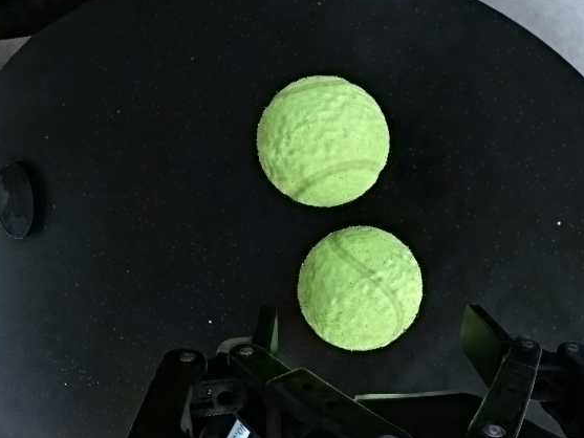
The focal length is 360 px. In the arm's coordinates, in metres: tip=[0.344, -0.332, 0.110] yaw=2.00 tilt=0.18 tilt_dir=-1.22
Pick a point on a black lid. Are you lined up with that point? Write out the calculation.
Black lid: pixel (11, 184)
Where the gripper would land: (371, 275)
Offset right in the picture ≈ -0.333 m
Offset up in the picture ≈ 0.053 m
Picture right, in the arm's axes = (cos(yaw), sin(yaw)) = (cos(2.00), sin(2.00)) = (-0.416, 0.909)
Picture up, in the arm's axes = (-sin(yaw), cos(yaw)) = (-0.909, -0.416)
Move = offset right × picture right + offset up × picture up = -0.333 × (-0.416, 0.909) + 0.053 × (-0.909, -0.416) = (0.090, -0.325) m
Goal = tip + move = (0.344, -0.332) + (0.090, -0.325) = (0.434, -0.657) m
Length of the move = √(0.090² + (-0.325)²) = 0.337 m
Lined up (within 0.02 m)? 0.337 ≥ 0.02, so no
